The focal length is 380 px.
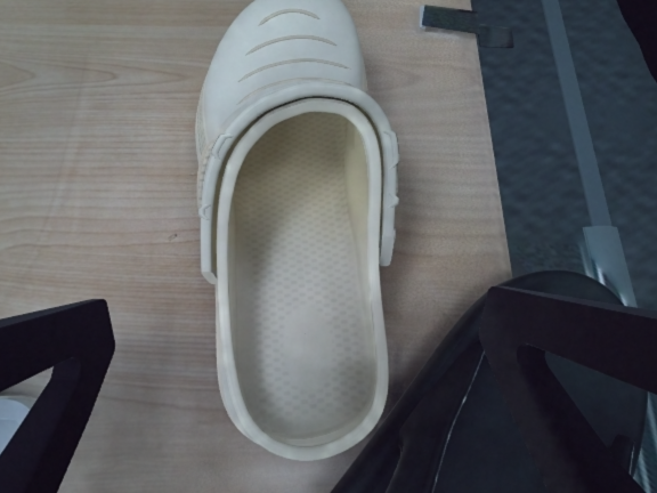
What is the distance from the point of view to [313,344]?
0.190 metres

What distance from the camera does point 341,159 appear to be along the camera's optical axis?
22.4 cm

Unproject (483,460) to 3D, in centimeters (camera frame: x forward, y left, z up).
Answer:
(19.0, -7.2, -10.2)

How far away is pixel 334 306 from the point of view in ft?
0.645

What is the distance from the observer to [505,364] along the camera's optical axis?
0.085m

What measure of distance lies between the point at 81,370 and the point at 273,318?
121 mm

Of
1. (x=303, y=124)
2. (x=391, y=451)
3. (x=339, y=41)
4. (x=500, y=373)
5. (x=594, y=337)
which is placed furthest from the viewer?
(x=303, y=124)

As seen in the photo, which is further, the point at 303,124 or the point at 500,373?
the point at 303,124

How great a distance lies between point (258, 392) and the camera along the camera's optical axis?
179 millimetres

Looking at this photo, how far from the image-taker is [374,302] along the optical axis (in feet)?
0.565

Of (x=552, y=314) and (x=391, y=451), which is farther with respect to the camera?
(x=391, y=451)

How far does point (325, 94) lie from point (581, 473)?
12.9 cm

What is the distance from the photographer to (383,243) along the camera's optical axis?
176 mm

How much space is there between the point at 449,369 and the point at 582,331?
0.140 m

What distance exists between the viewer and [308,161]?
0.747ft

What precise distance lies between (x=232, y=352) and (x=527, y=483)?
0.152m

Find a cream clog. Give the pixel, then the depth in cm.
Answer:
(315, 192), 22.0 cm

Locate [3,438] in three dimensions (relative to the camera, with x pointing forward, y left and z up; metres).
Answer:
(0.179, 0.167, -0.099)
